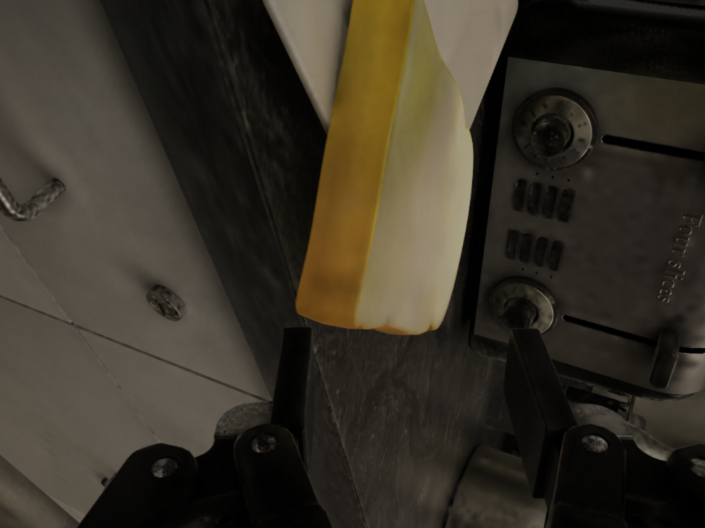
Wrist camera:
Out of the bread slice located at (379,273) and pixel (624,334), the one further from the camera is pixel (624,334).
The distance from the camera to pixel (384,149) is 19.9 centimetres.
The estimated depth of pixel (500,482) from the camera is 72.8 centimetres.
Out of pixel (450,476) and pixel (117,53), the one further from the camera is pixel (450,476).
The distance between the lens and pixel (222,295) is 31.4 centimetres.
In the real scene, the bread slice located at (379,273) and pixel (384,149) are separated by 3.9 centimetres, point to point.
